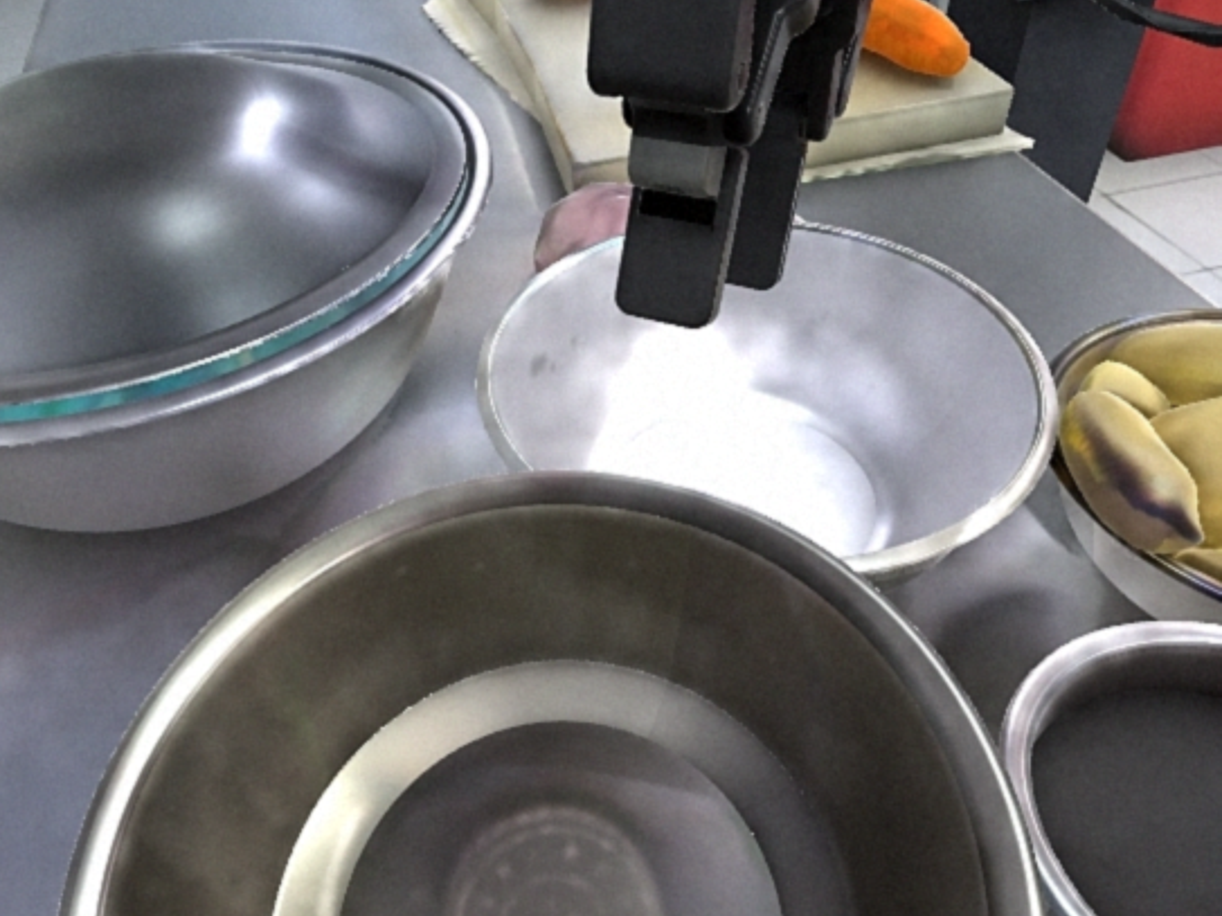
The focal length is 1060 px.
The peeled potato at 1144,509 — how wide is it in reality? A rough figure will do.
Approximately 3 cm.

Next: overall length of the peeled potato at 1144,509. A rough figure will do.
Approximately 7 cm.

Estimate how far from the lens the peeled potato at 1144,509 is. A rough figure will do.
Approximately 34 cm.

